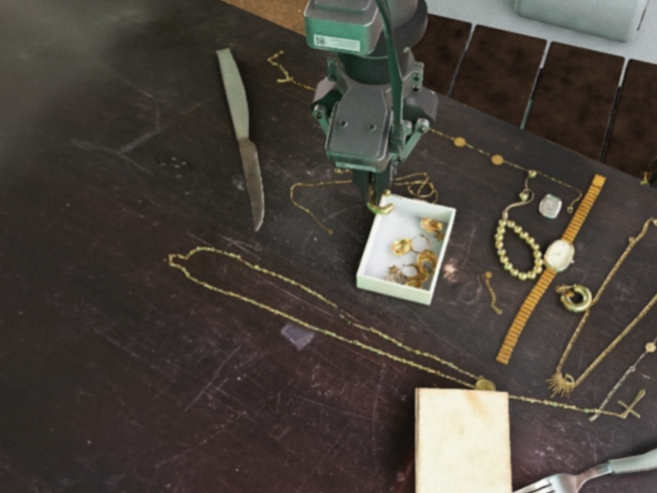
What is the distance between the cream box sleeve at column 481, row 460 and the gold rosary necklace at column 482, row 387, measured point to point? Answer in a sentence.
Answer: A straight line from the cream box sleeve at column 481, row 460 to the gold rosary necklace at column 482, row 387 would be 7.2 cm long.
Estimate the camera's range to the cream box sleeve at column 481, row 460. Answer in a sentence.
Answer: From the lens, the cream box sleeve at column 481, row 460 is about 62.9 cm away.
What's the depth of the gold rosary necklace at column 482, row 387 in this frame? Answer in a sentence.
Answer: The range from the camera to the gold rosary necklace at column 482, row 387 is 68.4 cm.
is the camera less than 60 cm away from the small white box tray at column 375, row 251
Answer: no
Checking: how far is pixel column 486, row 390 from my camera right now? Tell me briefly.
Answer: Pixel column 486, row 390 is at a depth of 68.3 cm.
